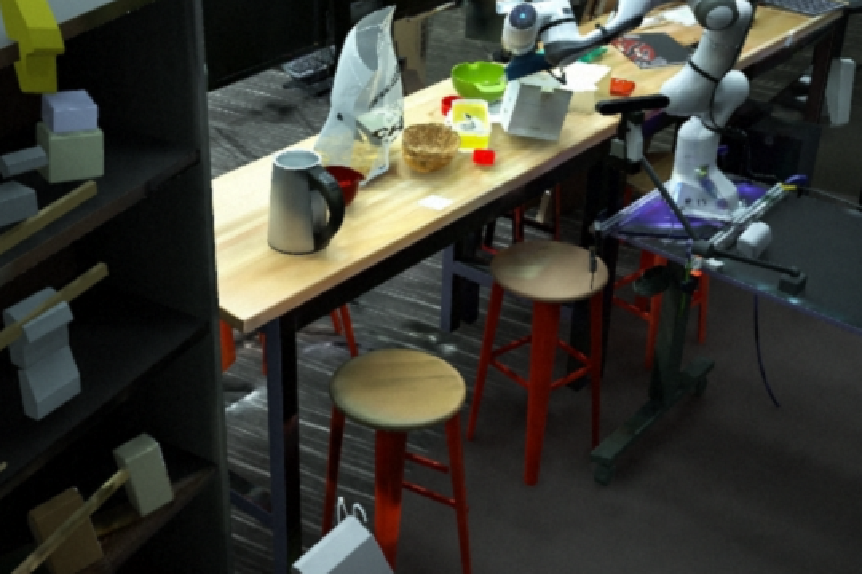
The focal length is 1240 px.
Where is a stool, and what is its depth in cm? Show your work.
Pixel: (510, 268)
Opposite edges: (529, 484), (543, 241)
Size in pixels = √((543 − 529)² + (484 − 241)²) = 243 px
Real size ≈ 72.8 cm
Distance from the camera = focal length × real size / size in pixels = 1240 × 72.8 / 243 = 371.5 cm
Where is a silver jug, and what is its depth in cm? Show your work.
Pixel: (299, 193)
Opposite edges: (303, 255), (311, 150)
Size in pixels = √((311 − 303)² + (255 − 150)²) = 105 px
Real size ≈ 25.2 cm
Distance from the camera = focal length × real size / size in pixels = 1240 × 25.2 / 105 = 297.6 cm
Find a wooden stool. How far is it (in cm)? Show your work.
Pixel: (391, 389)
Opposite edges: (396, 349), (396, 552)
Size in pixels = 552 − 349 = 203 px
Real size ≈ 51.0 cm
Distance from the camera = focal length × real size / size in pixels = 1240 × 51.0 / 203 = 311.5 cm
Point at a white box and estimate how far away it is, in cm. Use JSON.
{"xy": [541, 114], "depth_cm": 350.6}
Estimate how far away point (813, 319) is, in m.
4.507
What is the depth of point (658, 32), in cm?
436.1
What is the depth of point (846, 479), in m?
3.738
